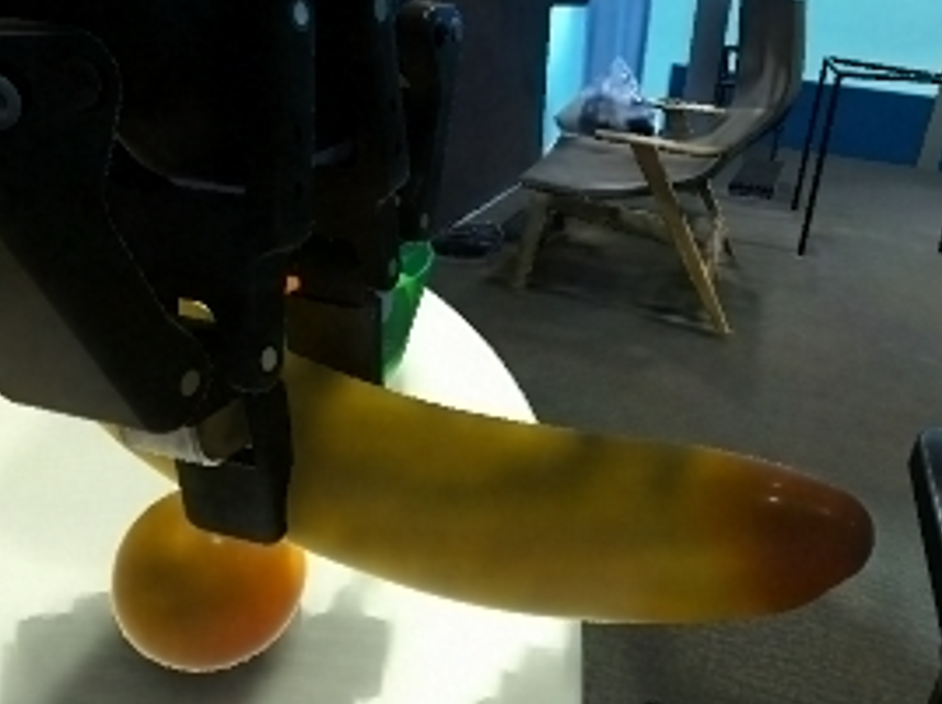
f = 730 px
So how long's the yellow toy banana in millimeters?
103 millimetres.
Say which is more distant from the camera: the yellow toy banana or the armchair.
The armchair.
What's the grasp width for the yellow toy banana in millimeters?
34 millimetres.
